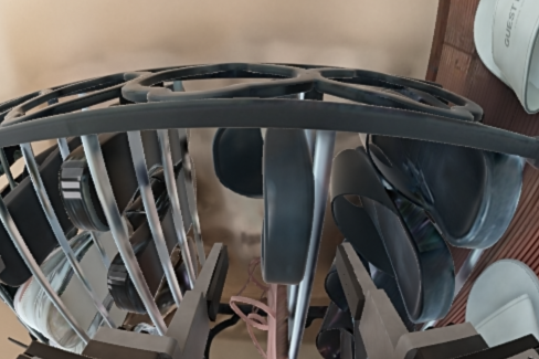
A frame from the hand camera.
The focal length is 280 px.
Prompt: Should the gripper go up or down in the onboard camera view so it's aimed squarely at the black slide near [243, 157]?
Response: Up

Prompt: After a 10 centimetres push forward along its pointing axis, is the end effector still shy of the pink sandal near [275, 317]?
Response: Yes

Prompt: wrist cam: the metal shoe rack near [158, 112] above or below the jaws' center line, how far
Answer in centimetres.
Response: 7.5 centimetres up

Prompt: Nearer to the end effector: the black sandal near [75, 168] or the spot at [155, 128]?
Response: The spot at [155, 128]

Prompt: How much approach distance remains between the fingertips and the metal shoe rack near [158, 112] (centimetres)?
Response: 0.9 centimetres

Prompt: Along the approach direction, how far is the black slide near [243, 157] past the fingertips (centimetres)?
Response: 18.7 centimetres

